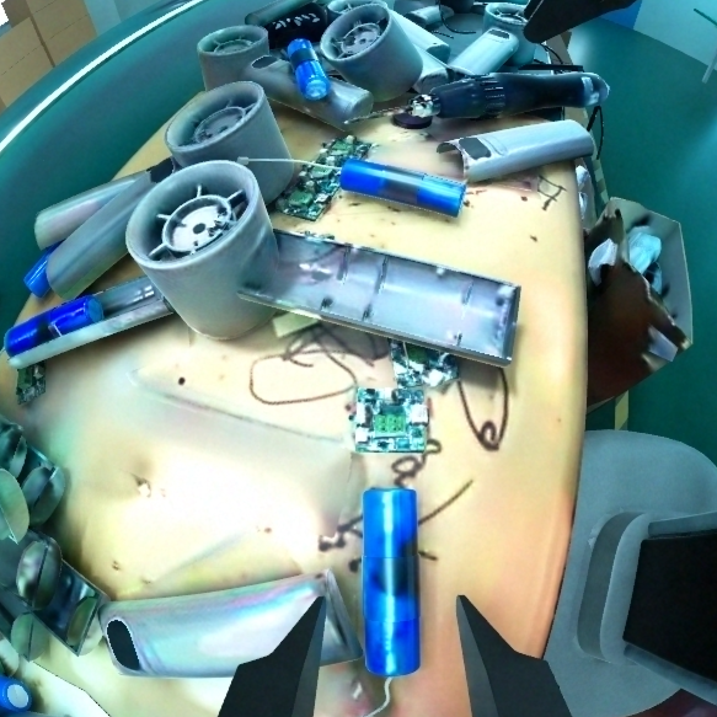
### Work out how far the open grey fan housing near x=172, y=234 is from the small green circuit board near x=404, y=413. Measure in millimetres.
115 mm

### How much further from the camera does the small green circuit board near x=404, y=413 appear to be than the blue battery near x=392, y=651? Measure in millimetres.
47 mm

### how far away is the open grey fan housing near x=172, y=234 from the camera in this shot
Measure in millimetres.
135 mm

